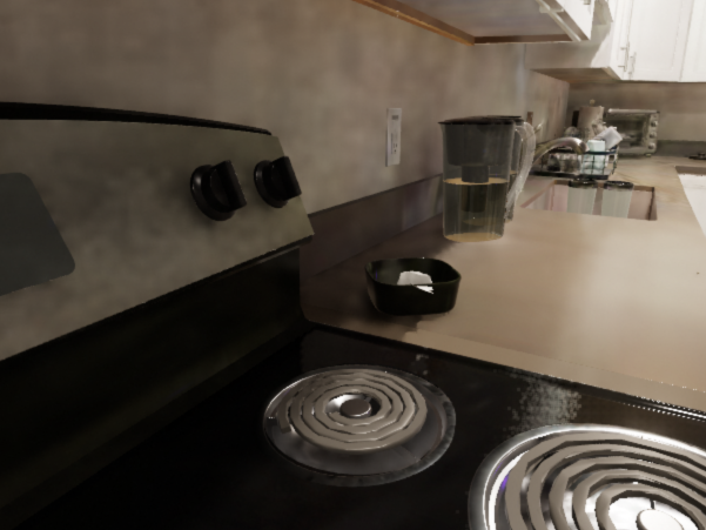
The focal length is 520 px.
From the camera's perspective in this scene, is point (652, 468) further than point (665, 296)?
No

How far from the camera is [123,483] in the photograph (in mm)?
408

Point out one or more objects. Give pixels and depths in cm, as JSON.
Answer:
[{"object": "water filter pitcher", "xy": [464, 215], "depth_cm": 110.0}]

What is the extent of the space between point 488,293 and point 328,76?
456mm

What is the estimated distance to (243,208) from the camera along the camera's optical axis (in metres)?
0.543

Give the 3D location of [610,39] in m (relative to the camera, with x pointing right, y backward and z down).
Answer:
(1.002, -1.954, -0.878)

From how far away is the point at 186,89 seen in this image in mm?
626

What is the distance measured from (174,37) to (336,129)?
0.381 m

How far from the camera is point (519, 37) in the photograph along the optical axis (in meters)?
1.316

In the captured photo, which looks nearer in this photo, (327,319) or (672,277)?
(327,319)

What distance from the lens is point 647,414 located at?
49.1 cm

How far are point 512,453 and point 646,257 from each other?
75.5 centimetres

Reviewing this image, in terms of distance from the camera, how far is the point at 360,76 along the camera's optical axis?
97.9 centimetres

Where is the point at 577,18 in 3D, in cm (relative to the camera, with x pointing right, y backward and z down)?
(45.6, -102.1, -50.2)

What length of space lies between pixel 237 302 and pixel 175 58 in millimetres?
297

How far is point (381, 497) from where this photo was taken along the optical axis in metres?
0.391

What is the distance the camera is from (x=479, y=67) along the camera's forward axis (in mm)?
1621

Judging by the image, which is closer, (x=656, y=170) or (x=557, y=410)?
(x=557, y=410)
